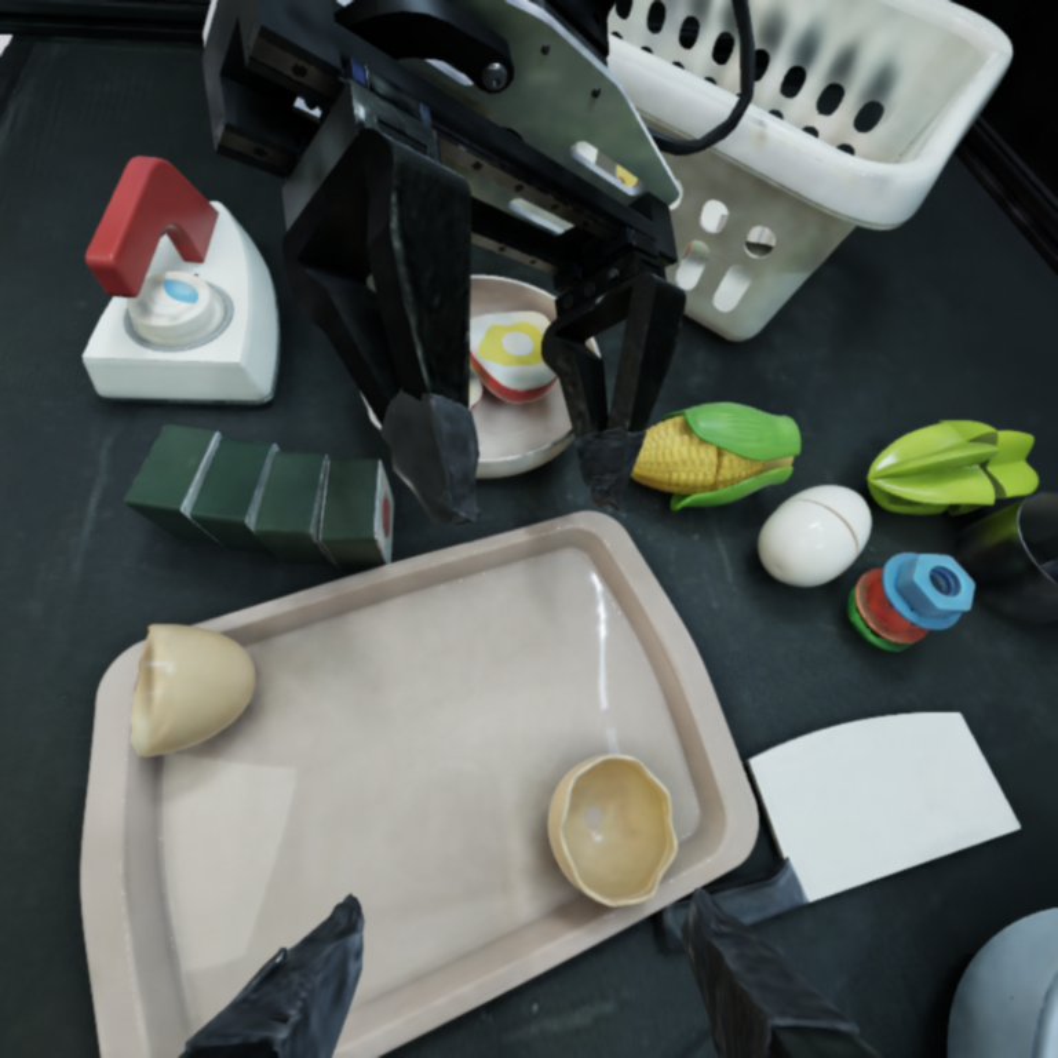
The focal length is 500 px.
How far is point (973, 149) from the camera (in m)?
0.422
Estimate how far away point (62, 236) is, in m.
0.288
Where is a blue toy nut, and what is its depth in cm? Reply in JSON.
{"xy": [912, 584], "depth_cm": 20.3}
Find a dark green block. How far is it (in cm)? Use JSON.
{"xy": [178, 471], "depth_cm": 19.3}
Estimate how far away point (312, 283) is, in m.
0.127
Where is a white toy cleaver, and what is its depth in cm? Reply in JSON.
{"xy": [880, 806], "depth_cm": 19.8}
